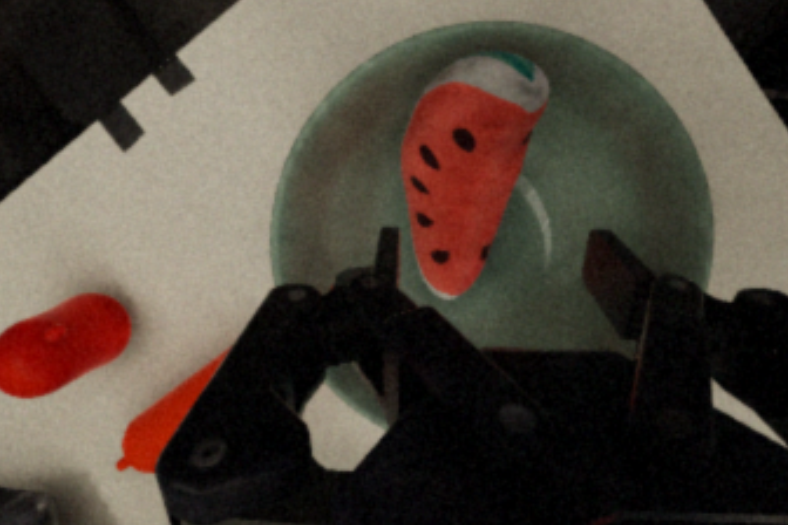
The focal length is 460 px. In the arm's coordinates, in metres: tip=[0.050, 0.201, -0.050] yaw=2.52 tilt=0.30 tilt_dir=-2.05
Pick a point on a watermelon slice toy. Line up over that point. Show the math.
Watermelon slice toy: pixel (477, 151)
Where the gripper would land: (479, 230)
Error right in the image ≈ -0.006 m
Error up in the image ≈ 0.034 m
Image right, in the arm's axes = (cos(yaw), sin(yaw)) = (cos(2.52), sin(2.52)) = (-0.813, 0.582)
Image up, in the arm's axes = (-sin(yaw), cos(yaw)) = (-0.582, -0.813)
Move = error right × image right + error up × image up = -0.006 × (-0.813, 0.582) + 0.034 × (-0.582, -0.813) = (-0.015, -0.031) m
Goal = tip + move = (0.050, 0.201) + (-0.015, -0.031) = (0.035, 0.170) m
Length of the move = √((-0.015)² + (-0.031)²) = 0.034 m
Lined up to begin with (within 0.02 m)? 0.034 ≥ 0.02, so no
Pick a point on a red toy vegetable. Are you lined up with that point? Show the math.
Red toy vegetable: pixel (50, 364)
Where the gripper would land: (479, 230)
Error right in the image ≈ -0.207 m
Error up in the image ≈ -0.070 m
Image right, in the arm's axes = (cos(yaw), sin(yaw)) = (cos(2.52), sin(2.52)) = (-0.813, 0.582)
Image up, in the arm's axes = (-sin(yaw), cos(yaw)) = (-0.582, -0.813)
Move = error right × image right + error up × image up = -0.207 × (-0.813, 0.582) + (-0.070) × (-0.582, -0.813) = (0.209, -0.064) m
Goal = tip + move = (0.050, 0.201) + (0.209, -0.064) = (0.259, 0.137) m
Length of the move = √(0.209² + (-0.064)²) = 0.219 m
Lined up (within 0.02 m)? 0.219 ≥ 0.02, so no
